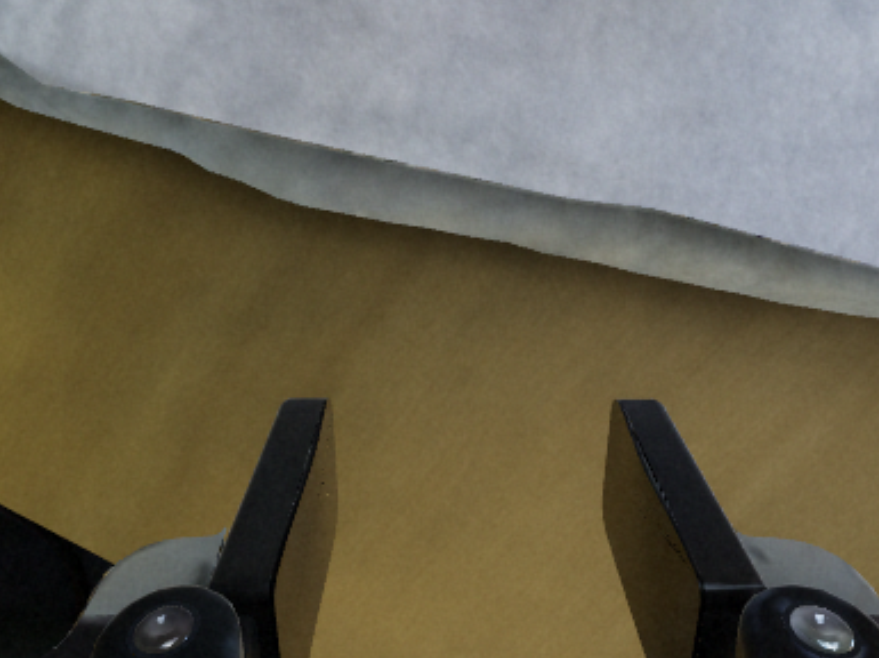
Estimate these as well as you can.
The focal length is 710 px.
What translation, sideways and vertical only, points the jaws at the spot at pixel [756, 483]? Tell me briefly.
Slide 3.1 in right and 2.2 in down.
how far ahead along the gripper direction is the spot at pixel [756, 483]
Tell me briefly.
Close to 2.6 in.
